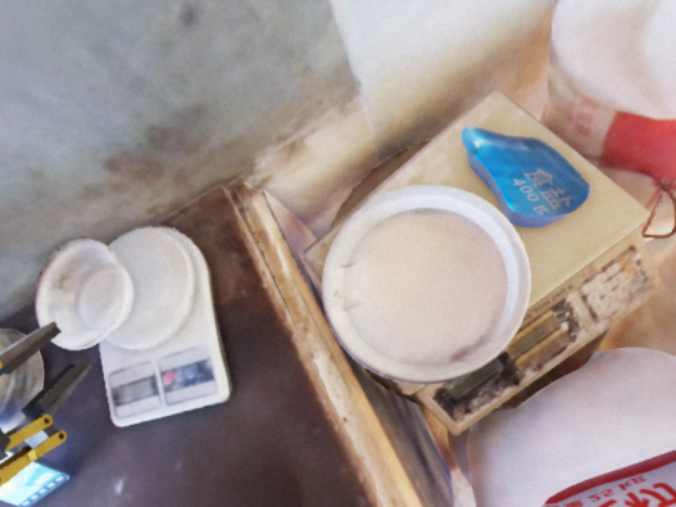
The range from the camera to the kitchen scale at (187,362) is 43.8 cm.
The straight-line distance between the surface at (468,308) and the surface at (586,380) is 18.7 cm.
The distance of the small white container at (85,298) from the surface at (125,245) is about 7.8 cm.
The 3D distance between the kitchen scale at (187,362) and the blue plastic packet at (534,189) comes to 40.5 cm.
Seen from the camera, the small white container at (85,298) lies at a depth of 46.8 cm.
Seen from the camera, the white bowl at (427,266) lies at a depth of 43.9 cm.
